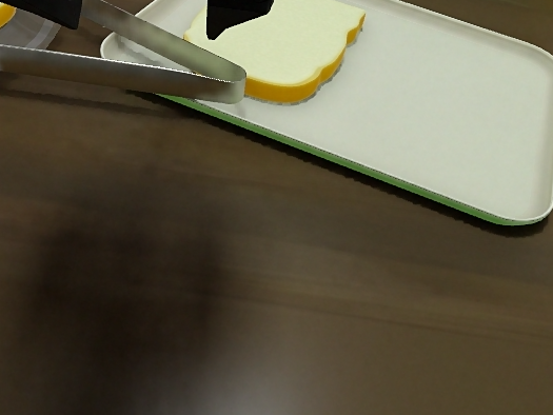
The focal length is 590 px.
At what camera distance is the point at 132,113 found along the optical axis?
371 millimetres

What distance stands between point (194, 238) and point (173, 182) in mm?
42

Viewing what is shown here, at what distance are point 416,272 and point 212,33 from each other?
165 millimetres

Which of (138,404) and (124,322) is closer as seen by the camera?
(138,404)

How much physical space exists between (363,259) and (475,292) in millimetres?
61

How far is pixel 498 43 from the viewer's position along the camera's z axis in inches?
19.41

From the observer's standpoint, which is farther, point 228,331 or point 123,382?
point 228,331

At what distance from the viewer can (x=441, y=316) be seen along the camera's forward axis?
0.298m

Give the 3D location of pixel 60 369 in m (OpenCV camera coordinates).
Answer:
(-0.090, 0.068, 0.250)

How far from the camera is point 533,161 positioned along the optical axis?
1.289 feet

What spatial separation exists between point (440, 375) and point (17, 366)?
0.610 ft

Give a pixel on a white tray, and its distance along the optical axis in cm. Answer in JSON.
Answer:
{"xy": [403, 64], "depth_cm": 45.3}

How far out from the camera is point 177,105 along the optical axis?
1.254ft

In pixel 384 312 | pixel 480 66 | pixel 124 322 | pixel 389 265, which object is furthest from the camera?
pixel 480 66

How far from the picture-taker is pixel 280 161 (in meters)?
0.360

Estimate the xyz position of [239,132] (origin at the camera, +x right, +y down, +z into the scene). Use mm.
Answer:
(-23, -47, 373)

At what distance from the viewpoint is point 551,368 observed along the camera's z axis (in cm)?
28.7

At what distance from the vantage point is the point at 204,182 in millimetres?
338
